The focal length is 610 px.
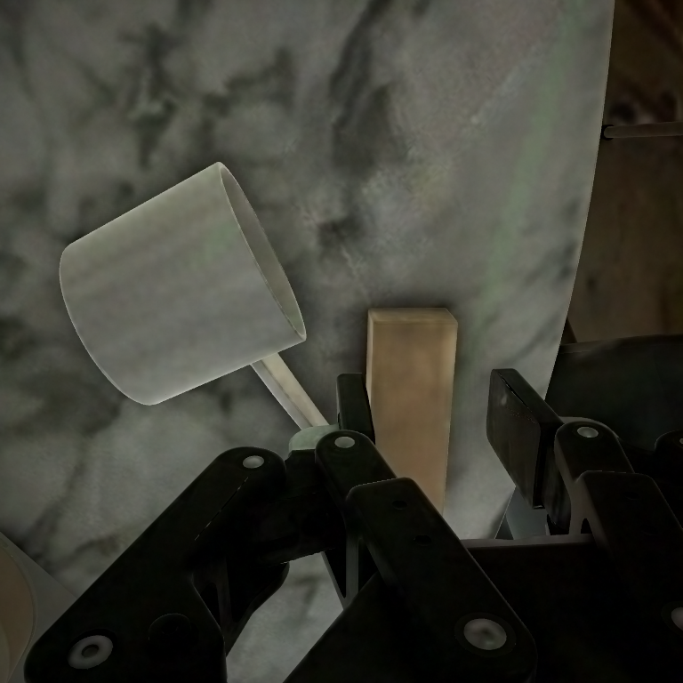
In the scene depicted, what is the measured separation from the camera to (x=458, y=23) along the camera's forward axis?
16.5cm

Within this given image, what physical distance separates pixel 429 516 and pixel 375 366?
0.290 feet

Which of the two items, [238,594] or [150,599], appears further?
[238,594]

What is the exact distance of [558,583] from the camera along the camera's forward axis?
0.291 feet

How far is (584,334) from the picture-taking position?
100.9 cm

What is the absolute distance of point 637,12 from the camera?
856mm

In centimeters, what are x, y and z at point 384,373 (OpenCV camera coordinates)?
(1.3, 1.0, 18.0)

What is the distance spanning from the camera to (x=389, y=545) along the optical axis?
3.42 inches

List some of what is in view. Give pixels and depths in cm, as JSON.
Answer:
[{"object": "white plastic scoop", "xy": [154, 301], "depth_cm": 13.8}]

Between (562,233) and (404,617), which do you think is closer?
(404,617)

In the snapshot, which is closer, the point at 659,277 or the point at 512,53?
the point at 512,53

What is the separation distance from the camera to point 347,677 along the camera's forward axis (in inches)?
2.91

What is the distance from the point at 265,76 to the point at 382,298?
0.071 meters

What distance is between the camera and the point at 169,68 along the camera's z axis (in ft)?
0.537

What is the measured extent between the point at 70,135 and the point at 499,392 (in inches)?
5.31

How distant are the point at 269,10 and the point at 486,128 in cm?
6.7

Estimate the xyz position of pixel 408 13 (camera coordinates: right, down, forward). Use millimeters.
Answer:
(18, -87, 163)

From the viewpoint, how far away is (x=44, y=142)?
0.549ft
